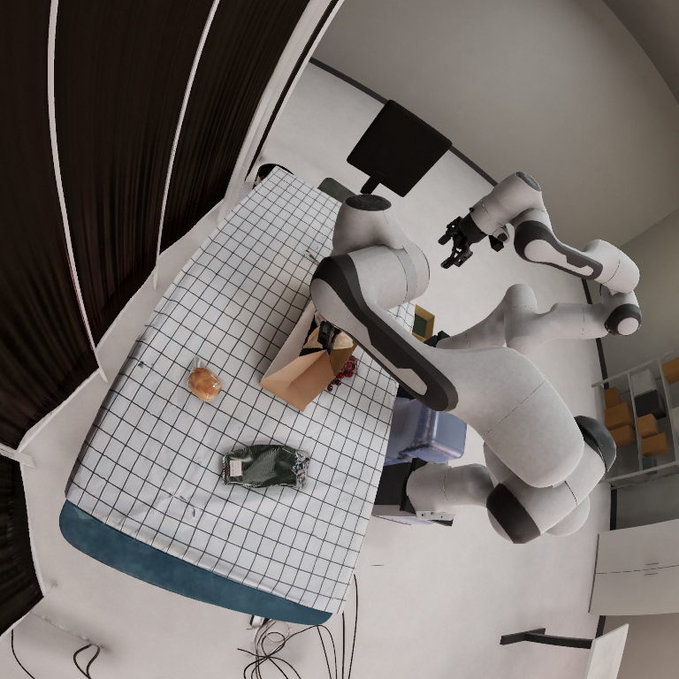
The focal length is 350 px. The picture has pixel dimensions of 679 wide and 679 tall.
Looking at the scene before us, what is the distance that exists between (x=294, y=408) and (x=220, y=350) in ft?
0.808

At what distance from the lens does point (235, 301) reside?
0.932 meters

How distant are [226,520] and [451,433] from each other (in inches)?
29.62

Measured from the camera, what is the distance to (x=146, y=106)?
0.563 m

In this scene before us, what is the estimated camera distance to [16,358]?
0.564 m

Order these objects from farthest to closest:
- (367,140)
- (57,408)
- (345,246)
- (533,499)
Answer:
(367,140) > (57,408) > (345,246) > (533,499)

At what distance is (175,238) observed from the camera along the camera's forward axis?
1410mm

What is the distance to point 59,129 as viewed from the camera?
361 millimetres

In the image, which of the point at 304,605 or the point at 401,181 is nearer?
the point at 304,605

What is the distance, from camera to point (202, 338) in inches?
33.27

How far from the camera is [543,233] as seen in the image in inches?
25.37

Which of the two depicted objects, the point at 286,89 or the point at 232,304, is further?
the point at 286,89

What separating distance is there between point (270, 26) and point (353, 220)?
0.901 meters

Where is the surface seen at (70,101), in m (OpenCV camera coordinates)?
(-0.433, -0.383, 0.342)

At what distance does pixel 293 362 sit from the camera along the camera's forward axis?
700 mm

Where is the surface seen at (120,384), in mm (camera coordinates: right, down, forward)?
(-516, 105, 701)

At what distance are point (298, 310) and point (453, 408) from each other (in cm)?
70.6
